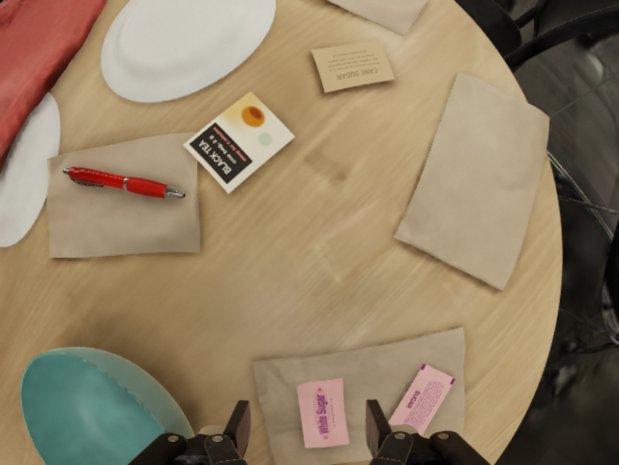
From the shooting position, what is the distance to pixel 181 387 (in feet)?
0.718

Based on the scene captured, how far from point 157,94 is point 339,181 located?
17.7cm

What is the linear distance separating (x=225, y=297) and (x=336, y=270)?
84 mm

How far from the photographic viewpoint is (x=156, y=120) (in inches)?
9.17

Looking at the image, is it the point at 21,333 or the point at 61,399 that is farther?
the point at 21,333

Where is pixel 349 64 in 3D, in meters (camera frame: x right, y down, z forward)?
(0.033, -0.137, 0.226)

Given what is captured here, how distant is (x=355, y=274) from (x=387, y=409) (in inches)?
4.44

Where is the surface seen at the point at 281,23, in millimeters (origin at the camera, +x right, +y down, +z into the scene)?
(-25, -189, 236)

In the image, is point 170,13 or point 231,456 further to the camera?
point 170,13

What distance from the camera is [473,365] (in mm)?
215

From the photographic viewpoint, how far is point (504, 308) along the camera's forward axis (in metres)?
0.218

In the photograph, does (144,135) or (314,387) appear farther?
(144,135)

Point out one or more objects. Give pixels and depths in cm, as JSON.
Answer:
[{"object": "small tan packet", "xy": [347, 60], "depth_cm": 22.7}, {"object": "brown paper", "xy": [482, 212], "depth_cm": 21.9}, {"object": "pink packet", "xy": [417, 395], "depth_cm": 20.7}]

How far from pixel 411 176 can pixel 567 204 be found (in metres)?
1.183

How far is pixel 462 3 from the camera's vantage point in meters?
0.511

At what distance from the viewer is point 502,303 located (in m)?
0.218

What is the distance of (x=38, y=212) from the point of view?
229 millimetres

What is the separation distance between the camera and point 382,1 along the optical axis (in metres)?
0.232
